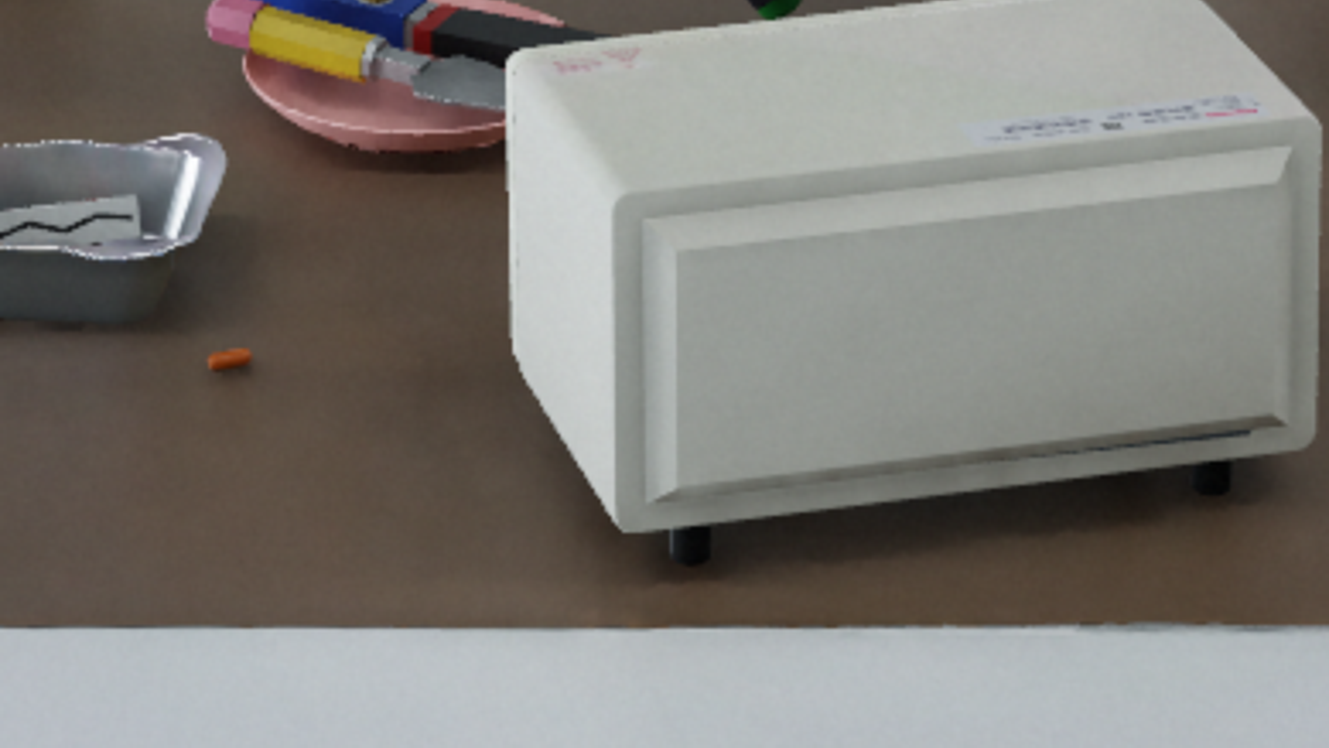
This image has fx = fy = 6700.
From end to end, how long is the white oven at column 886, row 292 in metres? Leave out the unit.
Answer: 0.41
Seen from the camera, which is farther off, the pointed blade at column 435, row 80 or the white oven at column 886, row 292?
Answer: pointed blade
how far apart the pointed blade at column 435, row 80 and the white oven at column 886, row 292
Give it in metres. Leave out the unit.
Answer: 0.57
